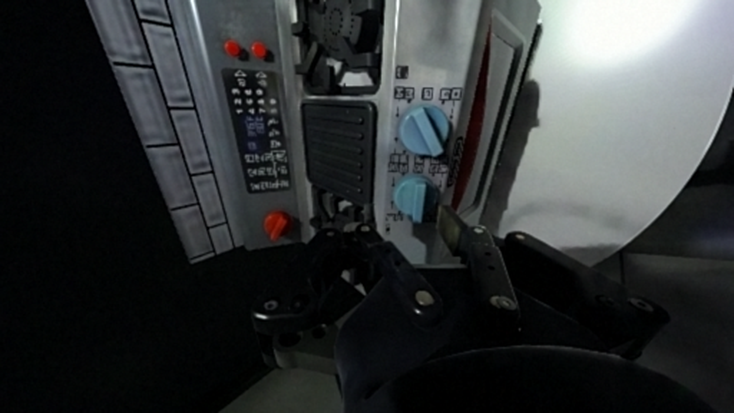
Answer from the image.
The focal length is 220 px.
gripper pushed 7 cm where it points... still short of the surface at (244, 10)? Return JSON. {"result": true}
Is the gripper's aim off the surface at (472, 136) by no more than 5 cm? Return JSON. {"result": false}
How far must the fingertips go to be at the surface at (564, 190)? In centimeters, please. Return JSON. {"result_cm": 40.5}
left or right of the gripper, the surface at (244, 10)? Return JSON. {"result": "left"}
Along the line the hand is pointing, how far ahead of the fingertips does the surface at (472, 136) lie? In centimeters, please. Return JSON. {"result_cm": 9.0}
